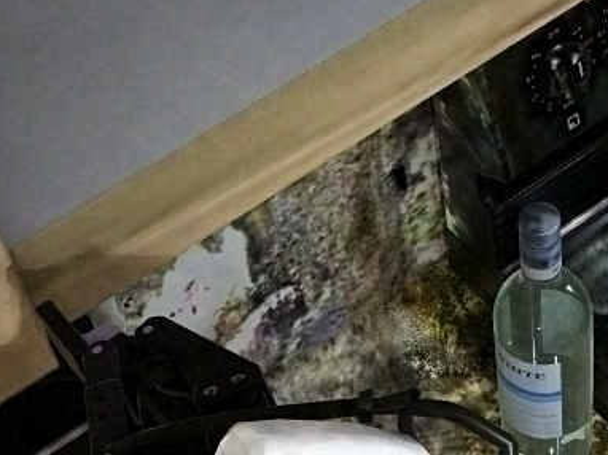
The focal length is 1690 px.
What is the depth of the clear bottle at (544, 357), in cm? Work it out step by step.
Actual size ≈ 7.4 cm
Endpoints: (496, 357), (593, 357)
Size in pixels = 593 - 496 = 97 px
Depth = focal length × actual size / size in pixels = 1690 × 7.4 / 97 = 128.9 cm
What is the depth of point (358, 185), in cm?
138.0
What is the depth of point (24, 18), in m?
0.825
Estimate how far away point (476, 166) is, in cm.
135.7
